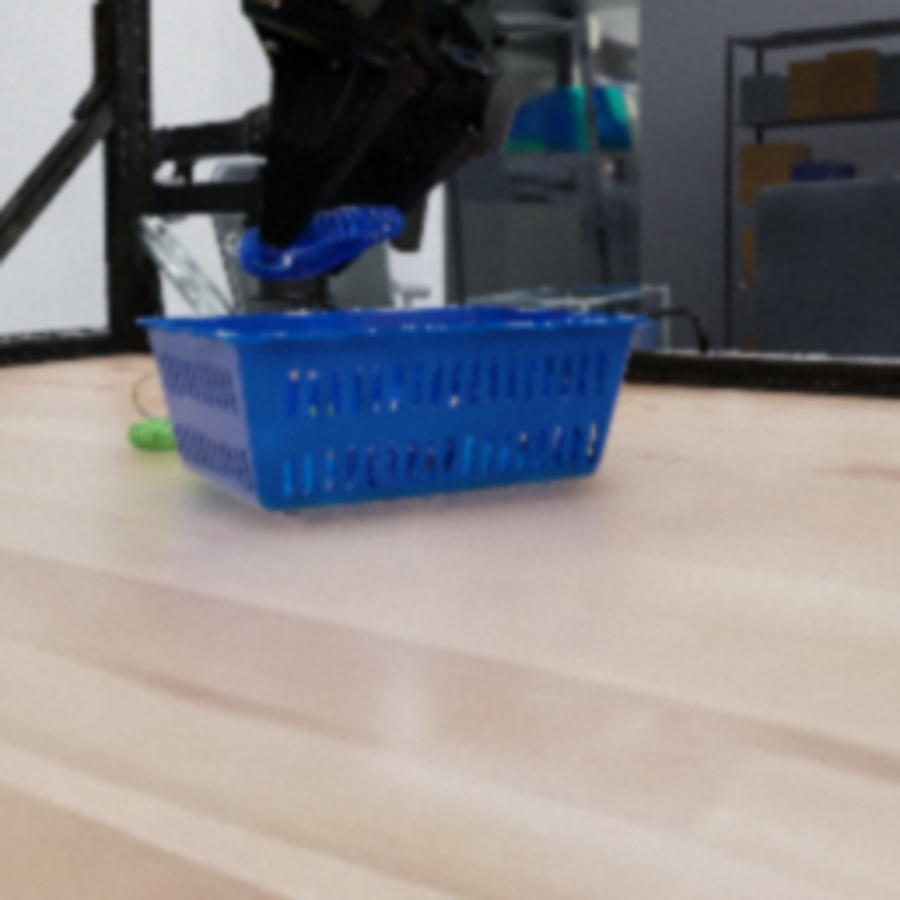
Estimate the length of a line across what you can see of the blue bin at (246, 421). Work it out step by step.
True size: about 15.6 cm
Edge pixels: (168, 417), (616, 400)
Size in pixels = sqrt((616 - 168)^2 + (417 - 400)^2) = 448 px
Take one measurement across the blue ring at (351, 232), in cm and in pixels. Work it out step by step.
True size: about 5.7 cm
Edge pixels: (242, 263), (402, 221)
Size in pixels = sqrt((402 - 242)^2 + (263 - 221)^2) = 165 px
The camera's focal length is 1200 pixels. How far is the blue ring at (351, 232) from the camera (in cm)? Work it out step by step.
Distance = focal length * true size / size in pixels = 1200 * 5.7 / 165 = 41.5 cm
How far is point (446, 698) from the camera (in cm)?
22.6
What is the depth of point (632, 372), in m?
0.73
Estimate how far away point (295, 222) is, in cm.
39.7
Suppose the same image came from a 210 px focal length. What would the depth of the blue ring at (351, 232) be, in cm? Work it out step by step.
Distance = focal length * true size / size in pixels = 210 * 5.7 / 165 = 7.3 cm
